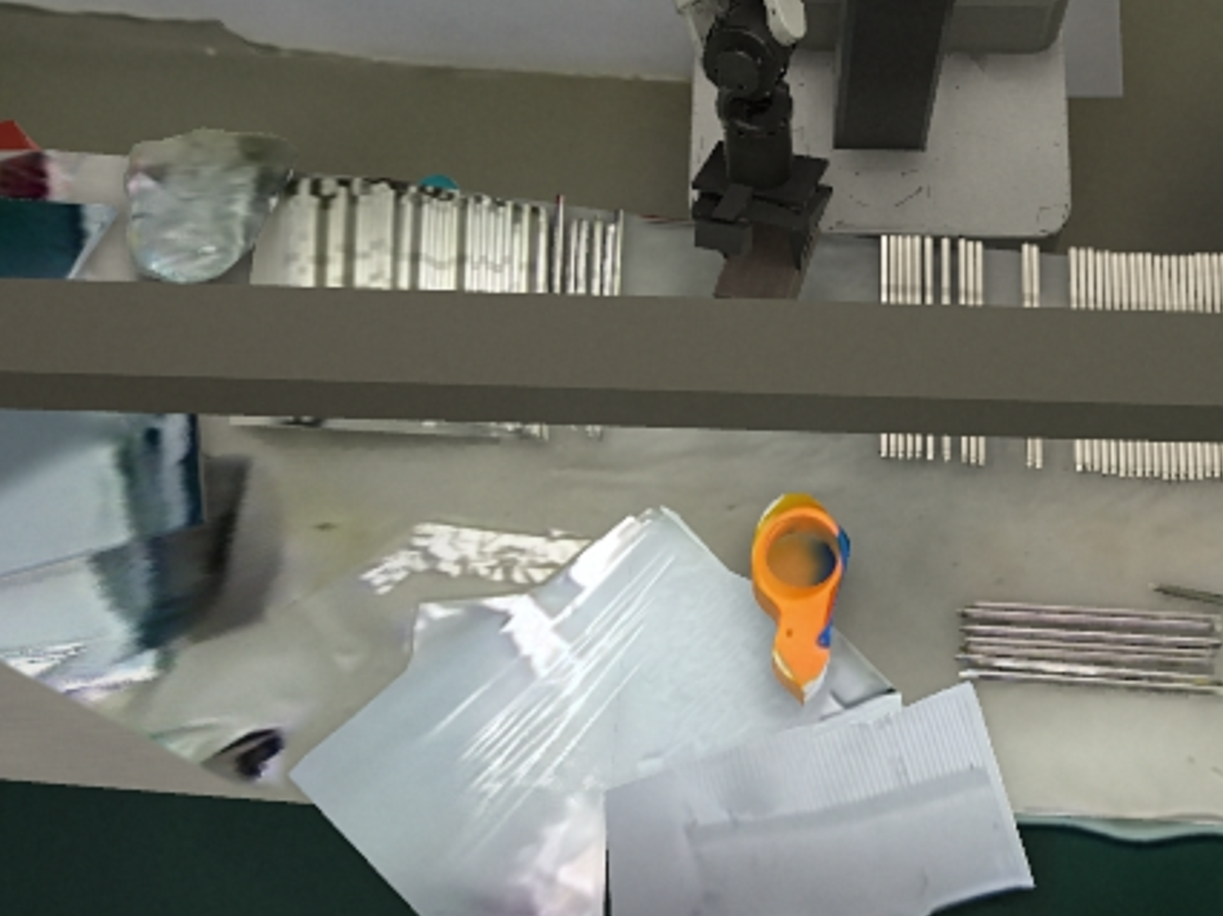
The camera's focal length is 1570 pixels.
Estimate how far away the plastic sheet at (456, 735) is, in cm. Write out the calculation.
Actual size ≈ 24.2 cm
Opposite edges: (339, 727), (614, 747)
Apparent size = √((614 - 339)² + (747 - 727)²) = 276 px
Distance from the camera = focal length · actual size / apparent size = 1570 · 24.2 / 276 = 137.7 cm
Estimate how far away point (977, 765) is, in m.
1.37
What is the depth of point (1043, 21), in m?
2.04
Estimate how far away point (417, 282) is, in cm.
147.9
